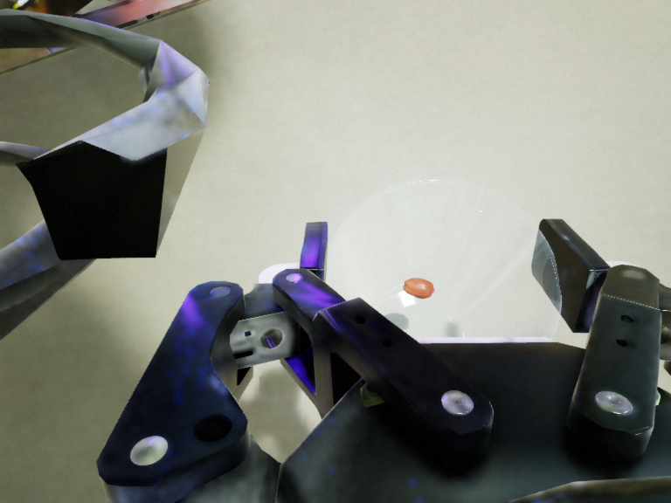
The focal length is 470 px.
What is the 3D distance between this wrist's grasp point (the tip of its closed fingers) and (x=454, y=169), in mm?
123

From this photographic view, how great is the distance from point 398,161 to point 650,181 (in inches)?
5.96

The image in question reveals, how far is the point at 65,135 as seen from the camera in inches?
11.39

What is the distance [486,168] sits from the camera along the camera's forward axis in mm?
283

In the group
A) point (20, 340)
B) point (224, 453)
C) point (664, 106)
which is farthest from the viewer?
point (664, 106)

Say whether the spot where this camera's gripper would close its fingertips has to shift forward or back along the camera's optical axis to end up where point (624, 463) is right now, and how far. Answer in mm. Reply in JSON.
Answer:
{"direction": "back", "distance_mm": 101}

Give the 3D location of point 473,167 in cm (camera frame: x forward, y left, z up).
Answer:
(28.4, -8.3, 5.1)

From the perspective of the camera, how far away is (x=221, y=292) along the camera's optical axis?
0.381 feet

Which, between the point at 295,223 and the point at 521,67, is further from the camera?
the point at 521,67

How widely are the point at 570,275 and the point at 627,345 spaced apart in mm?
52

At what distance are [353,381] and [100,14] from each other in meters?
0.410

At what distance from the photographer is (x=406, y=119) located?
0.291m

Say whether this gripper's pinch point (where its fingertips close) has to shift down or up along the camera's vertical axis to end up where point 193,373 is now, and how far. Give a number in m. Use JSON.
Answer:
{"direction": "down", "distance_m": 0.030}

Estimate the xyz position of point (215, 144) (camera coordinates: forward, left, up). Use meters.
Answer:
(0.288, 0.074, 0.066)

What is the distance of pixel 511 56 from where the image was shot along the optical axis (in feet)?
0.989

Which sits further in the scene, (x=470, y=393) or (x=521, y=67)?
(x=521, y=67)

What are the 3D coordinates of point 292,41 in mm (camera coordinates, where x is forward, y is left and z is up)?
(305, 28, 137)

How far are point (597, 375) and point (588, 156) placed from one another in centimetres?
24.2

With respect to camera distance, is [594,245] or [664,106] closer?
[594,245]

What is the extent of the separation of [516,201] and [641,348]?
202mm

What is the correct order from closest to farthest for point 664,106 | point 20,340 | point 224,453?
point 224,453 → point 20,340 → point 664,106

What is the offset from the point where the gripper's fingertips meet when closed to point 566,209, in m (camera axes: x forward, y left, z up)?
(0.102, -0.103, 0.019)

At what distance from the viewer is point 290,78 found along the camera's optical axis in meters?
0.298

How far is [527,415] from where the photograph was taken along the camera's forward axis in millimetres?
83

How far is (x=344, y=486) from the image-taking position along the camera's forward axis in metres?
0.072

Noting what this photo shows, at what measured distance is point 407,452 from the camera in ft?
0.251

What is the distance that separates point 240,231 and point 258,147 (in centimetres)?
5.5
